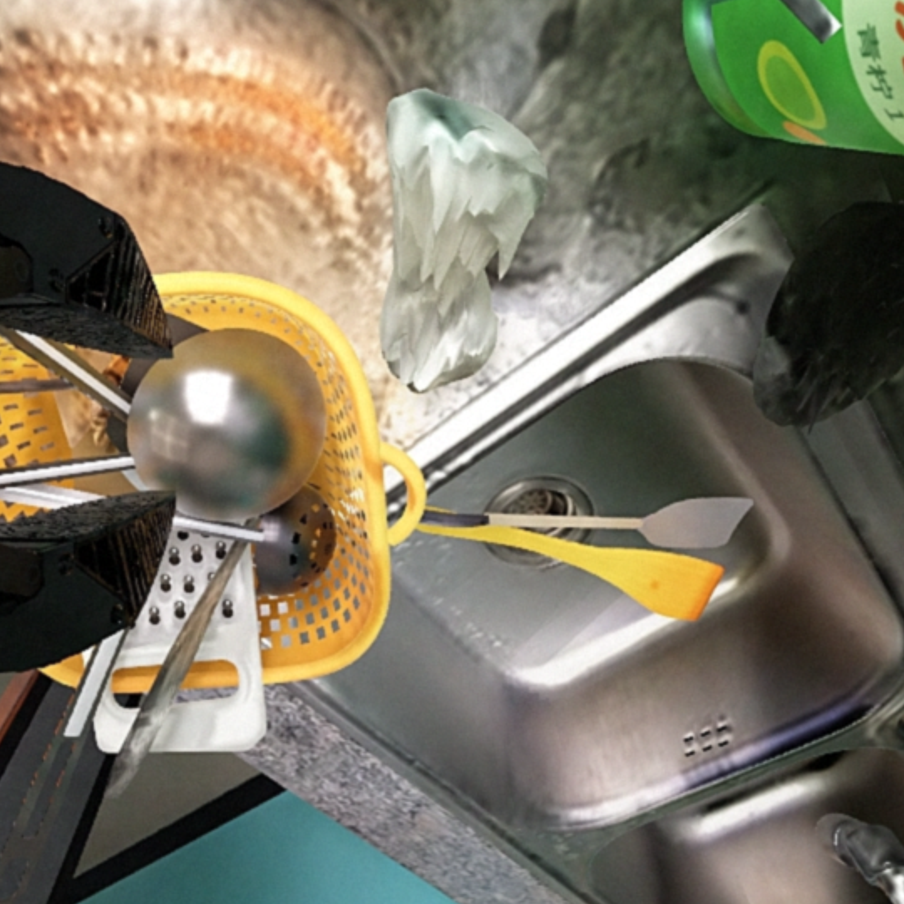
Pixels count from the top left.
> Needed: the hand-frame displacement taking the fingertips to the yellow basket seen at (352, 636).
Right: 3.5 centimetres, then down: 11.8 centimetres, then forward: 15.4 centimetres
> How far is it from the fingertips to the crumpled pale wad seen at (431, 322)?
Around 15.9 centimetres
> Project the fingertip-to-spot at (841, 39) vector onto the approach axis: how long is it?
Around 1.9 centimetres
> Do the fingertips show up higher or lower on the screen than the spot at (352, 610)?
Higher
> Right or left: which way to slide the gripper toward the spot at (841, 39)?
Right
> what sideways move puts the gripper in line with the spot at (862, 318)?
Right: 29.1 centimetres
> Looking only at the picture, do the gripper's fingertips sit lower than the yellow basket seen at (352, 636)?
No
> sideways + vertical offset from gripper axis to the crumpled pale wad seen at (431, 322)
Right: 7.9 centimetres, then up: 5.1 centimetres
